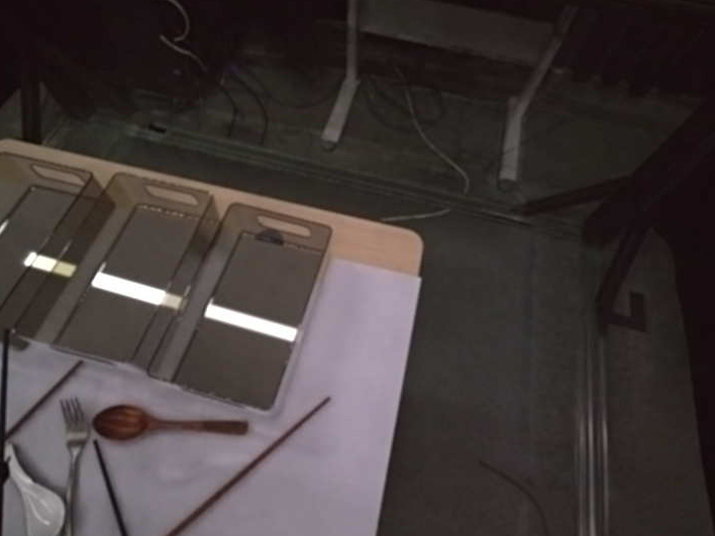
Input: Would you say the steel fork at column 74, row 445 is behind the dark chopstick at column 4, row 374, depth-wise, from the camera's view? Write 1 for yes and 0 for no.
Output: 1
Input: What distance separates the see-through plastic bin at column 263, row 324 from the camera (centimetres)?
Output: Maybe 54.9cm.
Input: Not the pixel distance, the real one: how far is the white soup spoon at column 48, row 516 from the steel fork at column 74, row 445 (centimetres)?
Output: 7.4cm or so.
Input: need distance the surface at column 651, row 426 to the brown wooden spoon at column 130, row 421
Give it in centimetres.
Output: Estimated: 133.2cm.
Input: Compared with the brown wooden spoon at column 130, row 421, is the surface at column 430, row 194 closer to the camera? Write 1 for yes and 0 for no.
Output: 0
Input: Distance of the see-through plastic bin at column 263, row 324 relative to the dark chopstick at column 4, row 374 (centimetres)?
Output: The distance is about 28.0cm.
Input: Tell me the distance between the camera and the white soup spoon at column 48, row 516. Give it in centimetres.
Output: Roughly 42.4cm from the viewpoint.
